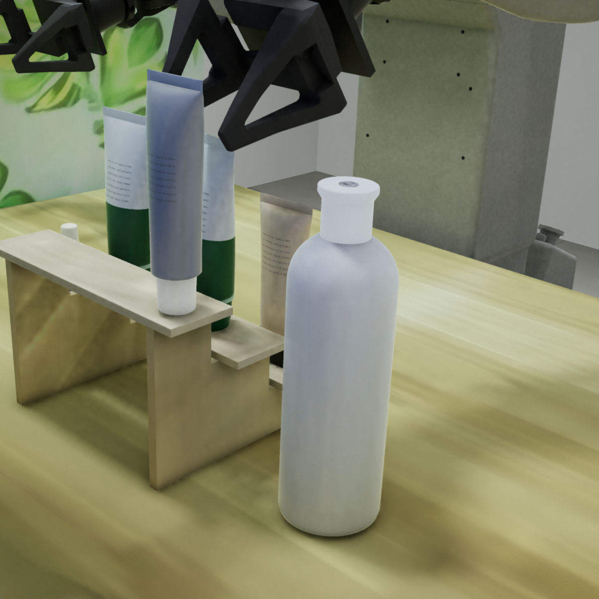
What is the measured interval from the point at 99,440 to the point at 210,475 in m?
0.088

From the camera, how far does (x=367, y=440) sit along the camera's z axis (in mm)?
546

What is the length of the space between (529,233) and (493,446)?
0.558 metres

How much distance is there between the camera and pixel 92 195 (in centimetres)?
118.4

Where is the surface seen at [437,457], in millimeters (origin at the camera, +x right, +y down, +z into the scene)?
(94, 108, 654)

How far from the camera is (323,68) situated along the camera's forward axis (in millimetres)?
541

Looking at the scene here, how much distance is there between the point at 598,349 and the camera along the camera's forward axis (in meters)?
0.826

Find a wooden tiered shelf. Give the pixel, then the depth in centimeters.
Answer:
[242,405], 64.2 centimeters

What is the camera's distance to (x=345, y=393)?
52.8cm

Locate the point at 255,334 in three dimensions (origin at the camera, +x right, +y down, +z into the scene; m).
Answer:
(-0.029, 0.023, 0.637)

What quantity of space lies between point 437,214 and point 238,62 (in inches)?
21.39

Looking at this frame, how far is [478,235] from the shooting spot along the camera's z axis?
1084mm

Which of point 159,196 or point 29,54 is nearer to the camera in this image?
point 159,196

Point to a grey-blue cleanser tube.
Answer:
(169, 118)

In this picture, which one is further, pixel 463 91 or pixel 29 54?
pixel 463 91

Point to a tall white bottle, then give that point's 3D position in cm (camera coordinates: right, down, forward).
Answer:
[338,344], at (2.1, 2.4, 51.6)

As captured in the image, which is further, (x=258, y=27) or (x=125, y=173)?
(x=125, y=173)

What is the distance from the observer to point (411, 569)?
21.37 inches

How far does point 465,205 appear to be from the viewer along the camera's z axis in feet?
3.524

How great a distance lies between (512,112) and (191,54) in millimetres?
451
